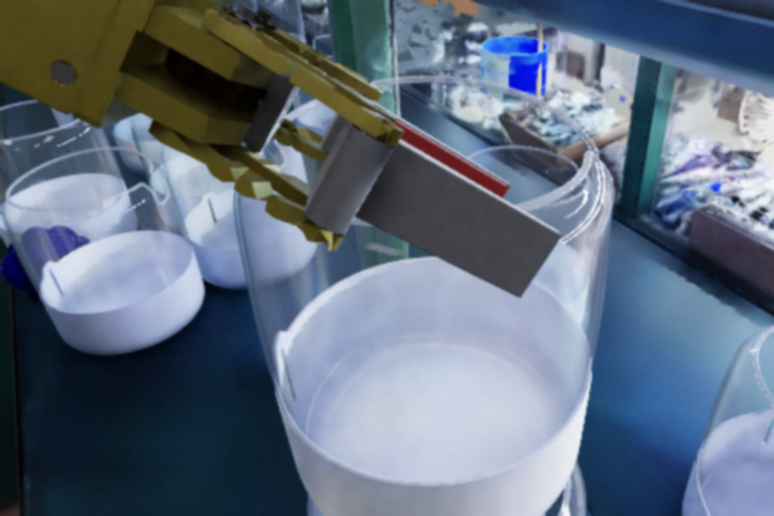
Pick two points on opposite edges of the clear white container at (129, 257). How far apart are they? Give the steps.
Physical size ~ 25.5 cm
Edge pixels: (67, 154), (144, 348)
Apparent size = sqrt((144 - 67)**2 + (348 - 154)**2) = 209 px
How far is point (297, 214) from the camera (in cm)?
14.4
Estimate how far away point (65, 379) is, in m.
0.700
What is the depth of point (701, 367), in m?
0.698
